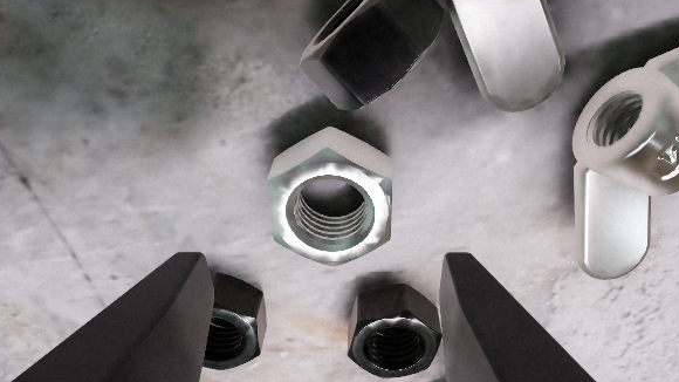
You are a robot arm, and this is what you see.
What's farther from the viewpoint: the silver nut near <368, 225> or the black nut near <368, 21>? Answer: The silver nut.
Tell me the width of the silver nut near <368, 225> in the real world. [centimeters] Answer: Roughly 2.4 cm.
